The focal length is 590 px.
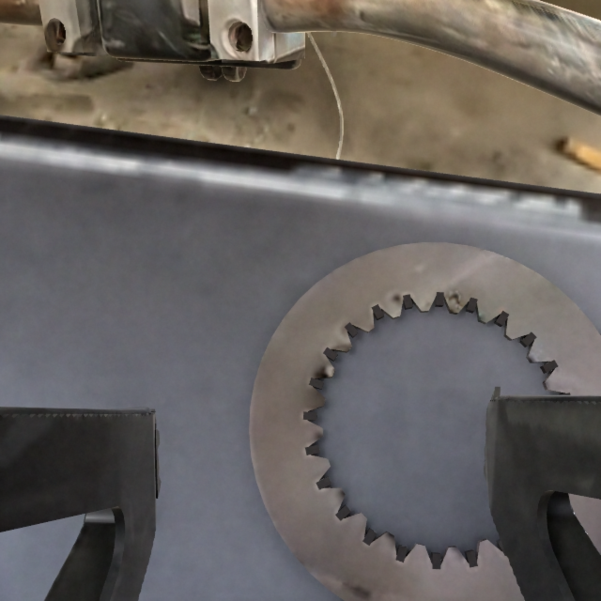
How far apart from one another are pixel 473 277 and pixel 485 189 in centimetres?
2.7

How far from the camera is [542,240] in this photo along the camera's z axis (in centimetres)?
16.3

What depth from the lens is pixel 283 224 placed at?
0.167 m

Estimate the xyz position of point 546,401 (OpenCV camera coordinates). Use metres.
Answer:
(0.027, 0.011, 0.065)

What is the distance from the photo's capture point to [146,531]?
76 mm

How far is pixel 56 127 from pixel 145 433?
0.135 meters

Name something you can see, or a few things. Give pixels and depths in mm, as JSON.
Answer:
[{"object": "clutch plate", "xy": [508, 295], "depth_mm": 158}]

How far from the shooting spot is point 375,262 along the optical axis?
0.161 meters

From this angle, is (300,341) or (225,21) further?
(225,21)

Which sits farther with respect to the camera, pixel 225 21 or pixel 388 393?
pixel 225 21

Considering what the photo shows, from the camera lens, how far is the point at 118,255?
0.167 m

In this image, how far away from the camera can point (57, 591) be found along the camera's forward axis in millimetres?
65

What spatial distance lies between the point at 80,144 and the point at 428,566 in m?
0.150

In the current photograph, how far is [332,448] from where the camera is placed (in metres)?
0.153

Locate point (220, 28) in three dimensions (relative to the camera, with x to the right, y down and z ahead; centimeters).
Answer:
(-3.4, -11.5, 25.2)

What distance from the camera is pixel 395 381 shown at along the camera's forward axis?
15.6 centimetres

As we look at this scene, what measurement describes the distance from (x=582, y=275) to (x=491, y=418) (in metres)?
0.095

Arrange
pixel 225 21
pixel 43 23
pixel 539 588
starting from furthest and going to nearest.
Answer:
pixel 43 23 → pixel 225 21 → pixel 539 588
